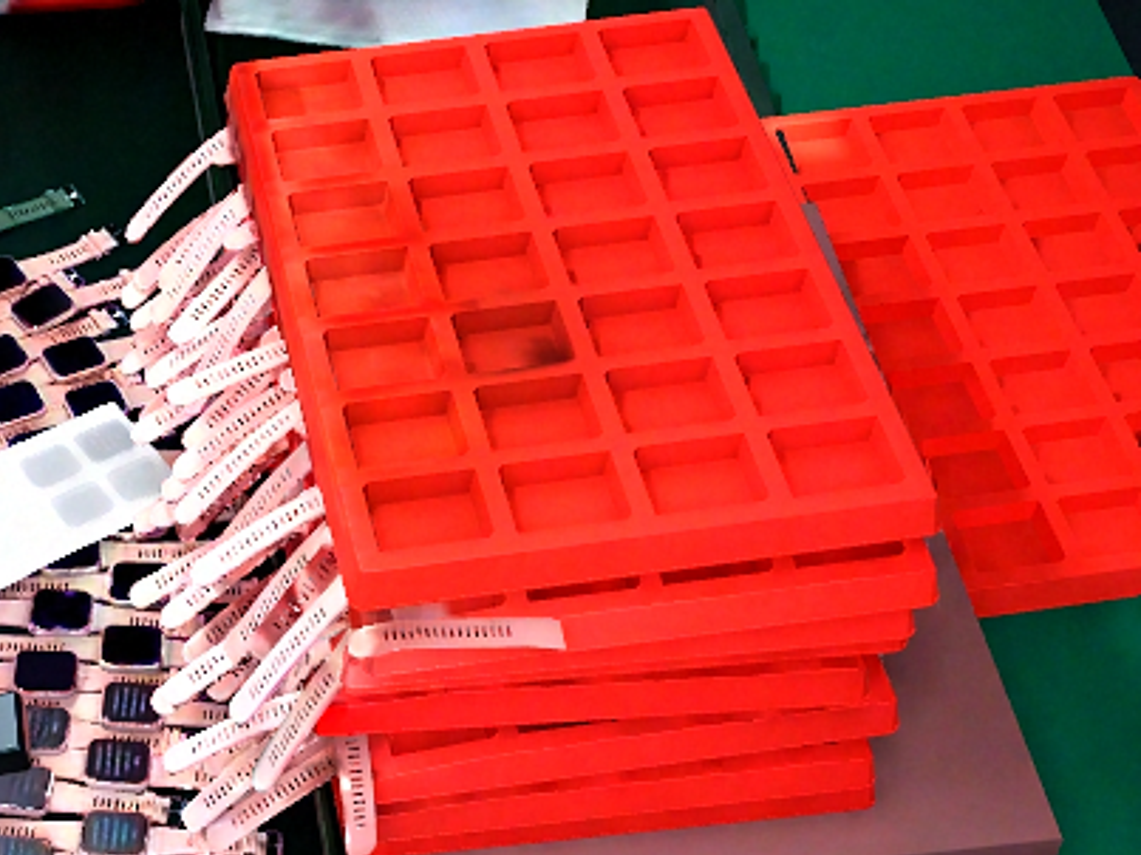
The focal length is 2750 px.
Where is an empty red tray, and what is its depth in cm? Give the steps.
Location: (448, 253)
Edge pixels: (283, 340), (829, 267)
Apparent size = sqrt((829 - 283)^2 + (340 - 267)^2) = 551 px
True size ≈ 33.4 cm
Depth = focal length * true size / apparent size = 2750 * 33.4 / 551 = 166.7 cm
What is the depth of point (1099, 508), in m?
1.946
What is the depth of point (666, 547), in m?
1.516
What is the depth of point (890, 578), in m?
1.560
